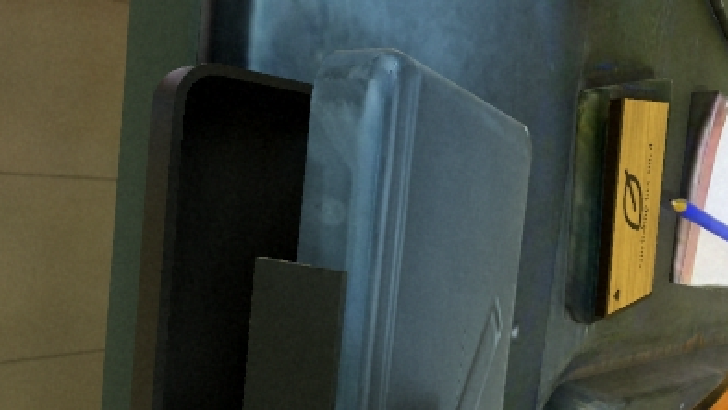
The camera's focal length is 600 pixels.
> The point at 714,200 is it farther from camera than the rectangular wooden block located at 630,265?
1: No
2: Yes
2
> The point at 346,211 — depth?
1: 8 cm
2: 17 cm
1
> From this vantage point, how far off is the point at 156,144?
1: 10 cm
2: 18 cm
1
